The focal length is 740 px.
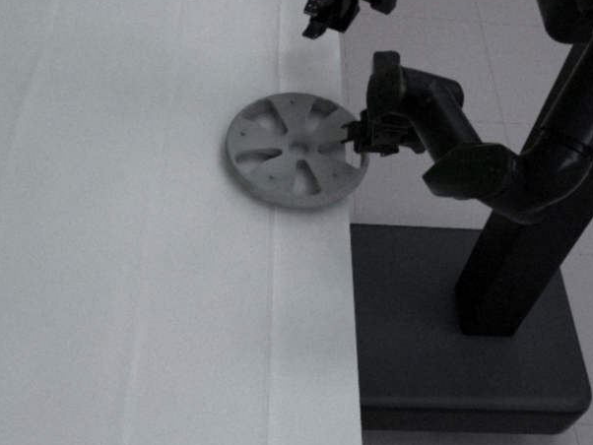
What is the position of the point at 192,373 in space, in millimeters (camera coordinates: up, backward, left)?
(-250, -1226, 172)

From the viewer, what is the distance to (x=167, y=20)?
1747 millimetres

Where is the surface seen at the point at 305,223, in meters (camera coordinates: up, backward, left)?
(-0.003, -1.428, -0.018)

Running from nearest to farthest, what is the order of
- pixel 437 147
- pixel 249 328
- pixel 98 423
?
pixel 437 147 < pixel 98 423 < pixel 249 328

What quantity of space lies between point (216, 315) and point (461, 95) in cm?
55.4

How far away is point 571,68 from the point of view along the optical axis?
1.380 meters

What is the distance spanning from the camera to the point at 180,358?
124.0 centimetres

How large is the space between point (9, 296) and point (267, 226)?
47.5 cm

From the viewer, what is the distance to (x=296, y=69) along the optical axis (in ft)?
5.526

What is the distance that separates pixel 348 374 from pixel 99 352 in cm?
41.5

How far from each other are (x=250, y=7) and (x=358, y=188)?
3.122 ft

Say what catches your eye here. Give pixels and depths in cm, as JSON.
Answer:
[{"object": "gray spoked wheel", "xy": [241, 137], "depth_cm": 148.8}]

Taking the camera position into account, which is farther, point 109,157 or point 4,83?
point 4,83

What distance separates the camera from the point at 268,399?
1.211 metres

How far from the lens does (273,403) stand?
3.962 feet

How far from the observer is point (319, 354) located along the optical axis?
1.266m

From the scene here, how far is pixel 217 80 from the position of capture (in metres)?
1.641

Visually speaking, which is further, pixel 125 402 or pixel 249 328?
pixel 249 328
